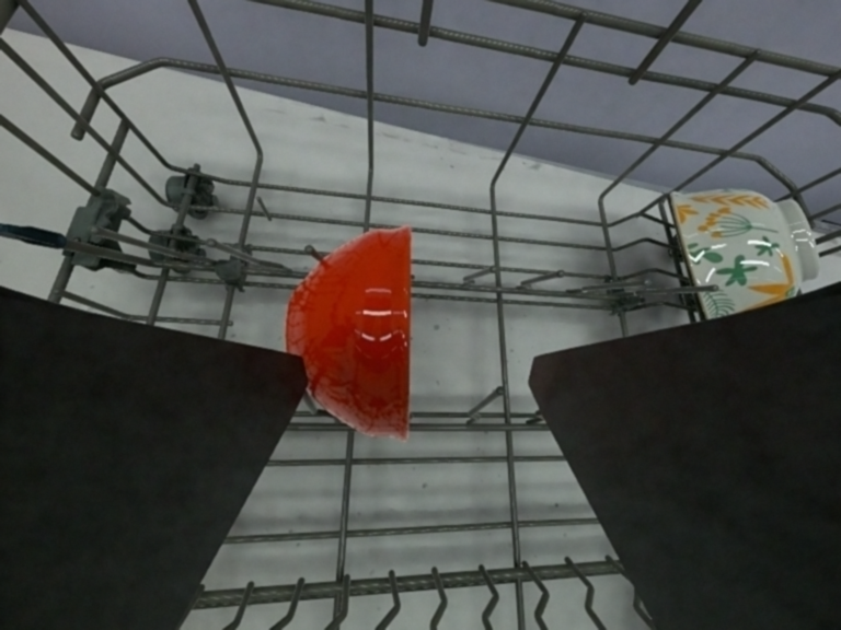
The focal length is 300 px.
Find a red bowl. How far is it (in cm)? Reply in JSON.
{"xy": [332, 319], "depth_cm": 11.5}
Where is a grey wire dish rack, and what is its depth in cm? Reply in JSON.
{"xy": [93, 241], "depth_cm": 15.7}
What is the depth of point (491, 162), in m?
0.320
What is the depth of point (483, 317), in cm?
27.0
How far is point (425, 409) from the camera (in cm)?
24.0
